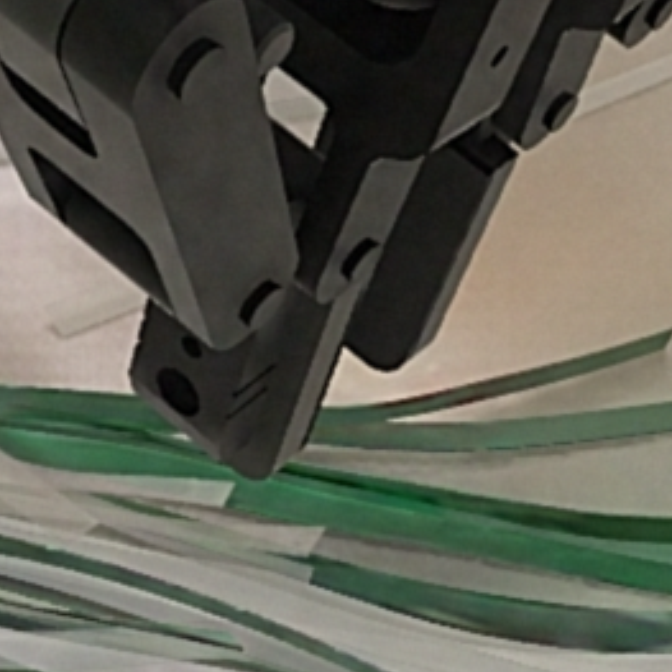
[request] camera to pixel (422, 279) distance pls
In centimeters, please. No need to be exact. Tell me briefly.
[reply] Roughly 25 cm.
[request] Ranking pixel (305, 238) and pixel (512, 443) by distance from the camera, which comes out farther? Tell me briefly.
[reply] My answer is pixel (512, 443).
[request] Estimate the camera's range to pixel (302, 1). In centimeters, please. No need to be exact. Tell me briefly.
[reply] The camera is 20 cm from pixel (302, 1).
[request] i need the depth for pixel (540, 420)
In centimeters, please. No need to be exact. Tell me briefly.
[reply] It's roughly 51 cm from the lens.
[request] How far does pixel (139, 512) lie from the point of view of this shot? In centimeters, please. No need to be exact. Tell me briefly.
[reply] Somewhere near 49 cm.
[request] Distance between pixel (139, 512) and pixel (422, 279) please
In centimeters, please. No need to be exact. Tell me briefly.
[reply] Roughly 25 cm in a straight line.
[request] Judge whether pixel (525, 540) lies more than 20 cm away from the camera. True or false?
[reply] True.
